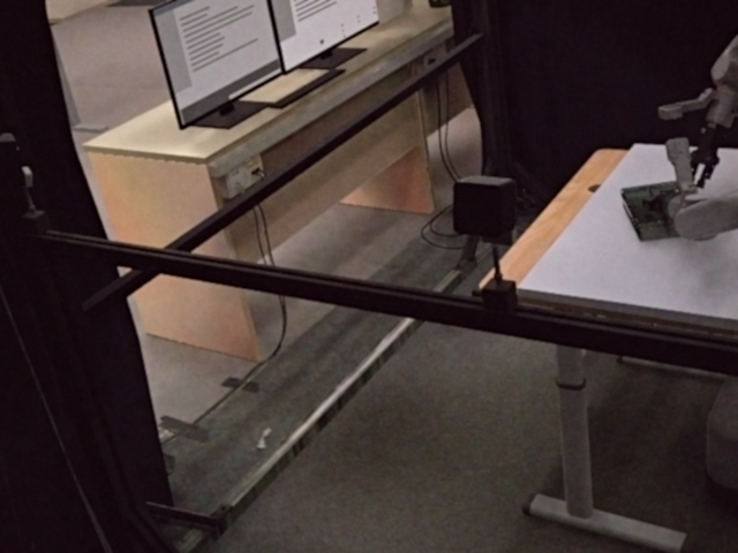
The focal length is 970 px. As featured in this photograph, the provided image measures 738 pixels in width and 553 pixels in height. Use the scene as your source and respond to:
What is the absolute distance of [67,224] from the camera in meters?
2.115

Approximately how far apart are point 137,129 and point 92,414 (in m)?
1.481

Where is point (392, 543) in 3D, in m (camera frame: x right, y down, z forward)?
(0.059, 0.669, 2.442)

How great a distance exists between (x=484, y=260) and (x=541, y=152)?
51.3 cm

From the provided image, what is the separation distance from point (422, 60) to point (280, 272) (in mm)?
2451

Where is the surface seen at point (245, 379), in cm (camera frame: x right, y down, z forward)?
(-40.8, 33.9, 319.4)

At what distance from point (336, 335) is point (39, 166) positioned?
1.510 m

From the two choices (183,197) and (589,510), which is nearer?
(589,510)

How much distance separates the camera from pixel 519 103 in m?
3.727

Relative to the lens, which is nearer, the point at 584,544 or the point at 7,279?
the point at 7,279

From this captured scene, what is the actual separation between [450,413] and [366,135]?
1.225 meters

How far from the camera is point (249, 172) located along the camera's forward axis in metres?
3.057

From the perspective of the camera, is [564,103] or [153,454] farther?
[564,103]

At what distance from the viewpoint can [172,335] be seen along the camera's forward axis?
137.73 inches

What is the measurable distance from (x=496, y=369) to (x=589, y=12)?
1.299m

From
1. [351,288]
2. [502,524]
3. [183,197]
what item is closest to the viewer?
[351,288]

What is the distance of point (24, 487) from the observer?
2071 mm

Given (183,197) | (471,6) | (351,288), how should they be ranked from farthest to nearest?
(471,6) → (183,197) → (351,288)

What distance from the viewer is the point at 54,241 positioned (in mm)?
1803

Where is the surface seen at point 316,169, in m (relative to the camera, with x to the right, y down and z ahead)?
(-0.184, -0.374, 3.412)

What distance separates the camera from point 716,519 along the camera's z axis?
2.347m

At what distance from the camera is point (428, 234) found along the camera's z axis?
3930mm

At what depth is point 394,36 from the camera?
12.590 feet
